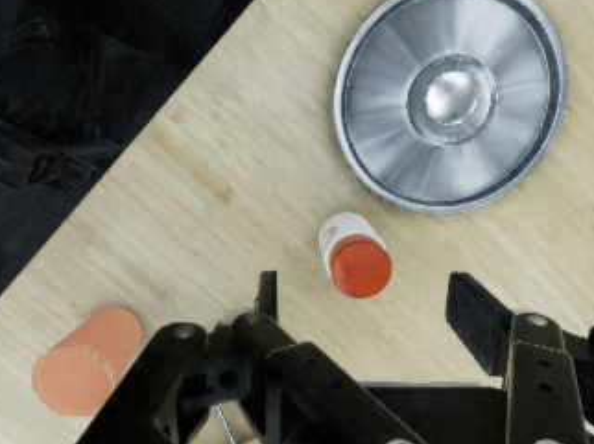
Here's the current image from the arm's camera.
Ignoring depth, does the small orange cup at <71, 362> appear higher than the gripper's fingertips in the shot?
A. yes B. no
B
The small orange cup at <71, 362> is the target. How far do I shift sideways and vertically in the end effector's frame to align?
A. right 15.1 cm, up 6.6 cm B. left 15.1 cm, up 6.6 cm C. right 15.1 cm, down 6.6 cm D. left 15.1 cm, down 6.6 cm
D
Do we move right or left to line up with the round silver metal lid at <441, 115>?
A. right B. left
A
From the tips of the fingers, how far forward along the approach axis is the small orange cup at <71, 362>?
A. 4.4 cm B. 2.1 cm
A
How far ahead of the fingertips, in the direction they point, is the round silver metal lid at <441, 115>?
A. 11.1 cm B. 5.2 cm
B
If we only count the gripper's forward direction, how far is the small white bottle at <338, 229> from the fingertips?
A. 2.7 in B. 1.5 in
B
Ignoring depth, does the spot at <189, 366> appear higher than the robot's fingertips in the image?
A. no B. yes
A
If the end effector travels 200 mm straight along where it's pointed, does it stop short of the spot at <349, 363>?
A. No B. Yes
A
